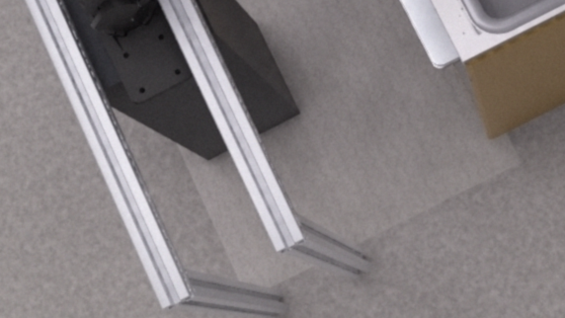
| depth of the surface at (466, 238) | 184 centimeters. |
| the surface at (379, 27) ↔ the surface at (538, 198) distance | 31 centimeters. |
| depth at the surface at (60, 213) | 195 centimeters. |
